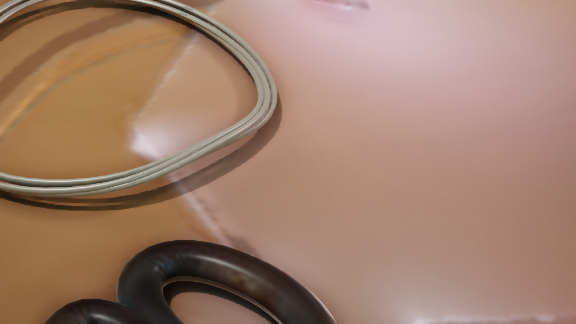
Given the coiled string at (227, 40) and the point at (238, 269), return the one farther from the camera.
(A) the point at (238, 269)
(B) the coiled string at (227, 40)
(B)
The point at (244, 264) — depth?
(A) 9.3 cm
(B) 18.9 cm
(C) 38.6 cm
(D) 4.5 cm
(C)
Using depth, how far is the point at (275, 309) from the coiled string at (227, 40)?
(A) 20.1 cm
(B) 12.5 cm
(B)
